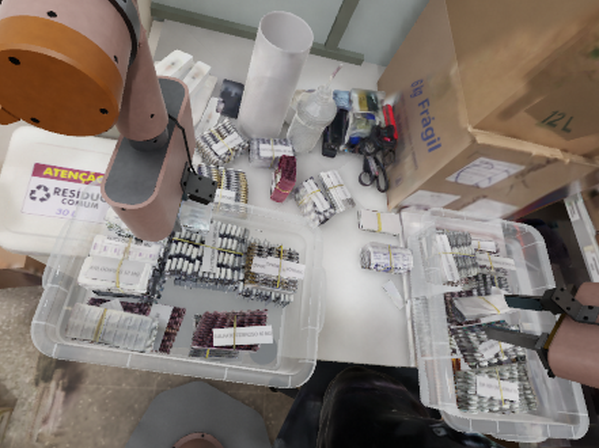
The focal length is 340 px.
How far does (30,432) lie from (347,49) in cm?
148.1

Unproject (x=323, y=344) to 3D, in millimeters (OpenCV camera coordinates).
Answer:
(38, 218, 601)

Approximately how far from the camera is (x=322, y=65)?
2.895ft

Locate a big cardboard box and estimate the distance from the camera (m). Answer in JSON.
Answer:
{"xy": [472, 175], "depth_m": 0.630}

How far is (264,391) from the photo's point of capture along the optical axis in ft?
4.047

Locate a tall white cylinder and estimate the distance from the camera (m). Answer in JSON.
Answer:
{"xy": [281, 40], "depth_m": 0.610}

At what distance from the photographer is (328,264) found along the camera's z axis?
666 mm

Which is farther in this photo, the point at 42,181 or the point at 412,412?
the point at 42,181

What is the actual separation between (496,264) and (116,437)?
122.5cm

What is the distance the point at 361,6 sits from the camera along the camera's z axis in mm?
801

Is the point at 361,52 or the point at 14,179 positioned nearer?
the point at 14,179

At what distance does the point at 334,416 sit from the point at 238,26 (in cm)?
90.9

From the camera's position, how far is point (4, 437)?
93.2 centimetres

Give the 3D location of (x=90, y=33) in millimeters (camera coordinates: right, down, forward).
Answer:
(-89, -80, 136)

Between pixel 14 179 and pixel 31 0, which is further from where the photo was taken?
pixel 14 179

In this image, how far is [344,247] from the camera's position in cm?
69.2

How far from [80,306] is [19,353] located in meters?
0.934

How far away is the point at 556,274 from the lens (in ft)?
3.177

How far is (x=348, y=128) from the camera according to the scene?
0.720 meters
